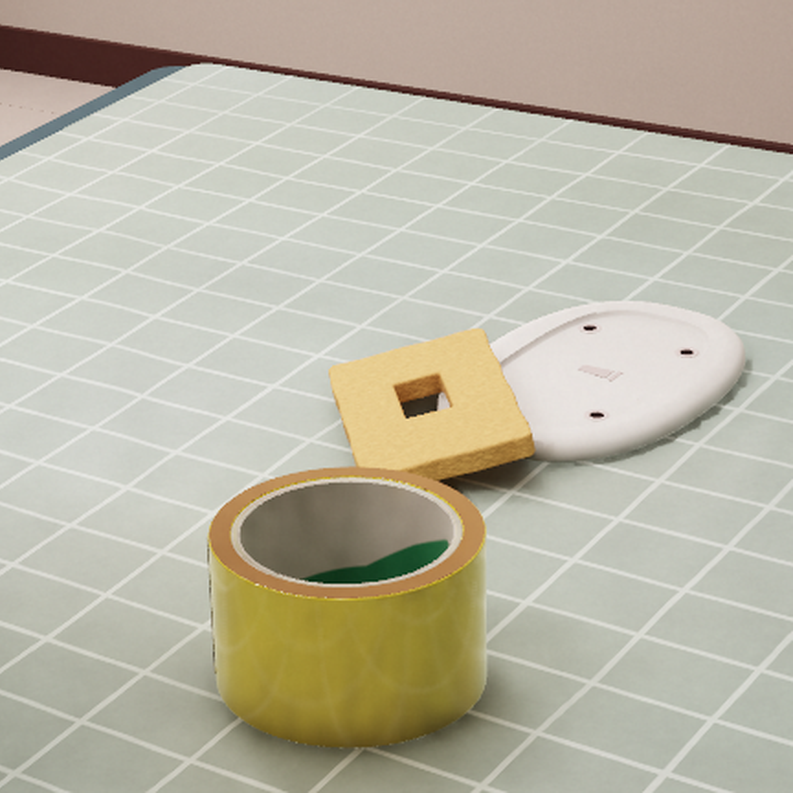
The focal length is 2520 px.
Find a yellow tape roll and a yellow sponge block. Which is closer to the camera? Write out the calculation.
Yellow tape roll: pixel (369, 558), depth ≈ 94.9 cm
Yellow sponge block: pixel (456, 448), depth ≈ 104.7 cm
Compare the depths: 94.9 < 104.7
Closer: yellow tape roll
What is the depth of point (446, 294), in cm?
123.9
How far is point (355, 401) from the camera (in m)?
1.11
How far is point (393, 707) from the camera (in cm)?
87.7
